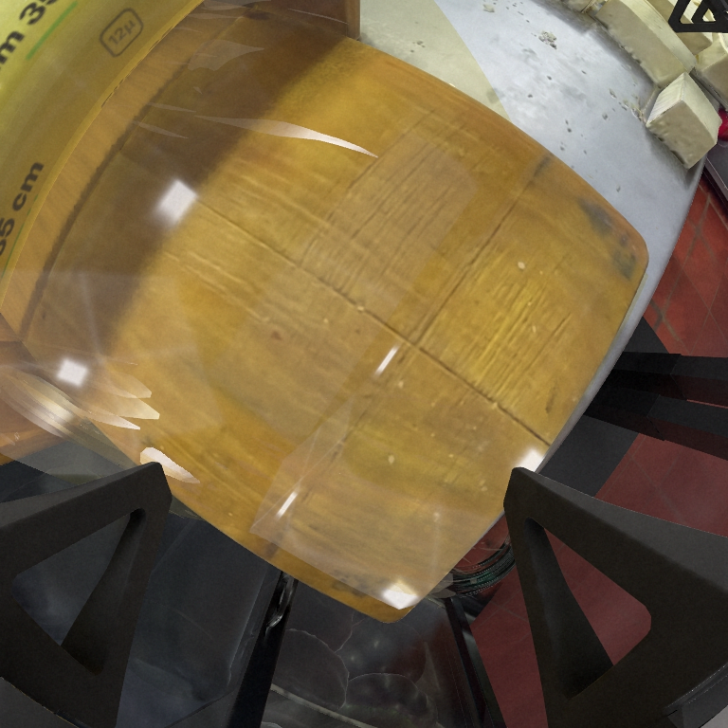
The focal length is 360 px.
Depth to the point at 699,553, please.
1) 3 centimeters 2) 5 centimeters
1)
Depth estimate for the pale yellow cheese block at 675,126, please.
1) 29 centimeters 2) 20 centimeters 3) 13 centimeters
2)
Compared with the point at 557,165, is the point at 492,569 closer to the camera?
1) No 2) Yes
1)
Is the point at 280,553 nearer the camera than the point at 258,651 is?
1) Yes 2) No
1)
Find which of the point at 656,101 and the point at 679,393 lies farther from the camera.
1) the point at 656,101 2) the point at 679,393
2)
